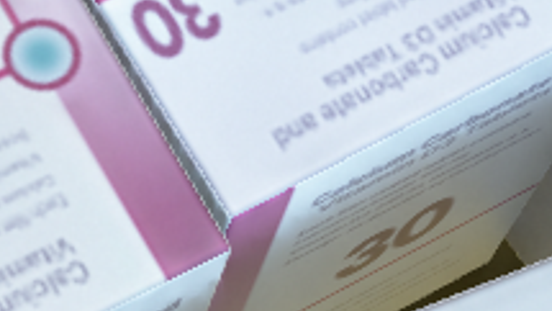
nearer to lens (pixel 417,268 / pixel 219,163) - Pixel 219,163
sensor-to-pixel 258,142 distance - 32cm
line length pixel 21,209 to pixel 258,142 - 3cm
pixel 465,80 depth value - 33cm
